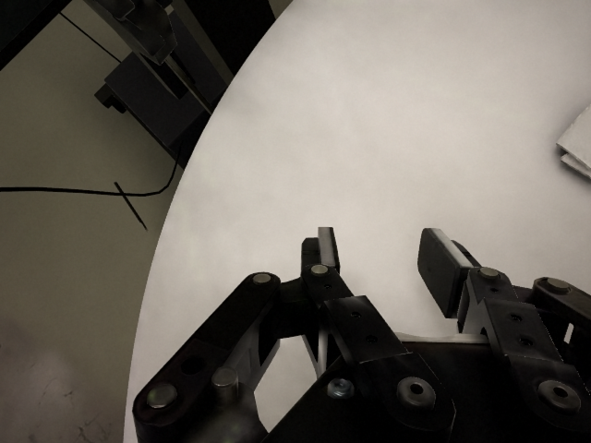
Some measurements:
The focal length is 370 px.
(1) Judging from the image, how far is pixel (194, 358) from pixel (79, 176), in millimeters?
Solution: around 1446 mm
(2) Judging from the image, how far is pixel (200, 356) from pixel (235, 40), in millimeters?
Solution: around 402 mm
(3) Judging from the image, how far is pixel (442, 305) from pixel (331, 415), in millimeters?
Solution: around 82 mm
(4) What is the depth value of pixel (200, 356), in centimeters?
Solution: around 8.4 cm
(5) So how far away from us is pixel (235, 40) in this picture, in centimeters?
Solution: around 41.0 cm
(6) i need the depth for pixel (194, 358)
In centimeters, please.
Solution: around 8.4 cm
